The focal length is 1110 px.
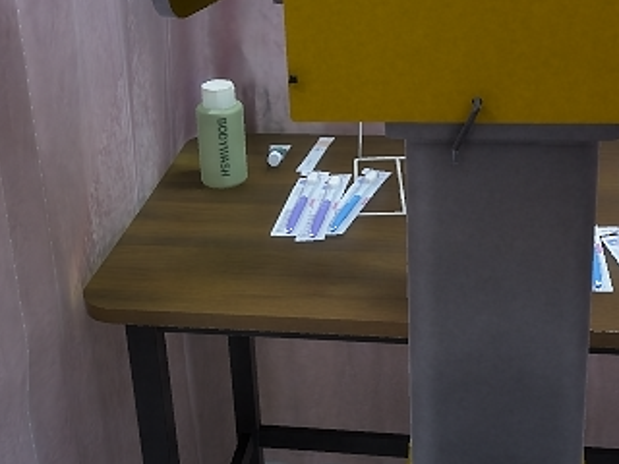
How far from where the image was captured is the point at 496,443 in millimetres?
939

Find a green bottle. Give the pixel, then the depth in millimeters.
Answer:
(219, 126), 1630 millimeters

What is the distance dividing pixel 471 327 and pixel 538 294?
60 mm

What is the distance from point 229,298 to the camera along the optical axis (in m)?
1.37

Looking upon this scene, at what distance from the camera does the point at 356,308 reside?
1333 mm

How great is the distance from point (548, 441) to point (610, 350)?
0.43 m

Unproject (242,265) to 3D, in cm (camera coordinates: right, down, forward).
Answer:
(-8.7, 4.4, 144.5)

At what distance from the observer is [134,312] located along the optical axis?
53.33 inches

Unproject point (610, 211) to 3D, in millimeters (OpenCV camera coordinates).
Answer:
(410, -28, 1540)

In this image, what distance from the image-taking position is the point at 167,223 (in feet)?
5.17

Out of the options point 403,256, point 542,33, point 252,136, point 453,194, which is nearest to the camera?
point 542,33

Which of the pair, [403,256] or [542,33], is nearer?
[542,33]

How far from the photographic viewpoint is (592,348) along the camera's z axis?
1.33 m

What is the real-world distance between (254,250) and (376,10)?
0.74 meters

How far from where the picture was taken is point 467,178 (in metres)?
0.84

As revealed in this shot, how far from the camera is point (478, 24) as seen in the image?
77.0cm

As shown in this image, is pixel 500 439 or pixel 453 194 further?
pixel 500 439

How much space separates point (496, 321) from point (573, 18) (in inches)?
10.01
